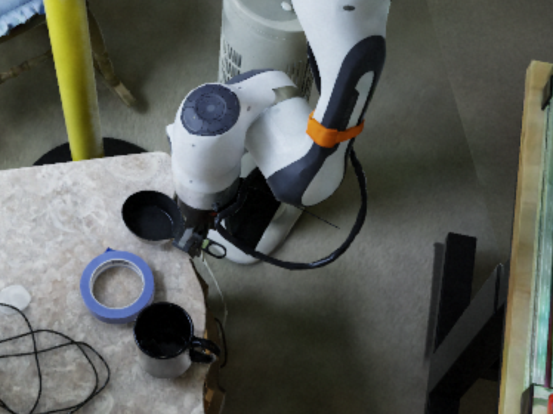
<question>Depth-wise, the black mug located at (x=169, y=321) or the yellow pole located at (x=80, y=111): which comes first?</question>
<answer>black mug</answer>
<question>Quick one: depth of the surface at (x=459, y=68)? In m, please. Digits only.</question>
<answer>2.35</answer>
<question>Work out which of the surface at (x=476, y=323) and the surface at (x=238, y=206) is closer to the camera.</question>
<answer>surface at (x=238, y=206)</answer>
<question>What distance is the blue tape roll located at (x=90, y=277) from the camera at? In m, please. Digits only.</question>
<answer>1.42</answer>
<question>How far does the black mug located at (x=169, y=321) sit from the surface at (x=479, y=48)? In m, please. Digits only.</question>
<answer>1.29</answer>
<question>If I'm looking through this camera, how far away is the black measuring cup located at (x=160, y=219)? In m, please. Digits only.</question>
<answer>1.50</answer>
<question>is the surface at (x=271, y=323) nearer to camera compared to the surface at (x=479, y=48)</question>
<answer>yes</answer>
